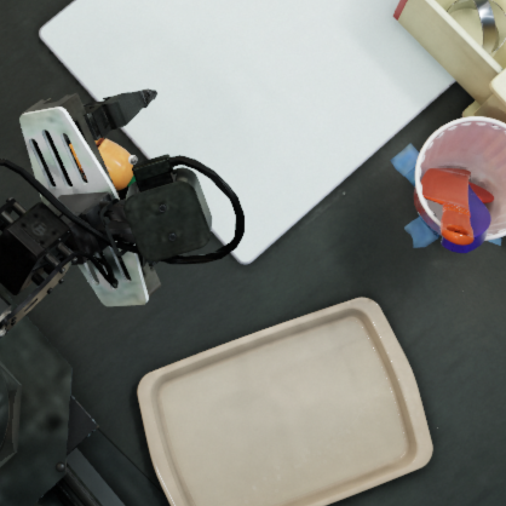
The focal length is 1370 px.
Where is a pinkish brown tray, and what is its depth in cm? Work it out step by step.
Location: (248, 442)
Edges: (153, 469), (412, 374)
Size in pixels = √((412 − 153)² + (469 − 374)²) = 276 px
Physical size ≈ 22.9 cm
Depth = focal length × physical size ÷ size in pixels = 1370 × 22.9 ÷ 276 = 113.7 cm
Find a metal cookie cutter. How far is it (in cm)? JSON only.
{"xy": [477, 1], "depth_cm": 114.5}
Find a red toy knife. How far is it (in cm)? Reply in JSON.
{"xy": [444, 189], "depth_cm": 111.9}
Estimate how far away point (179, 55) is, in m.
1.210
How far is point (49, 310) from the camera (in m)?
1.165
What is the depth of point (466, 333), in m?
1.170
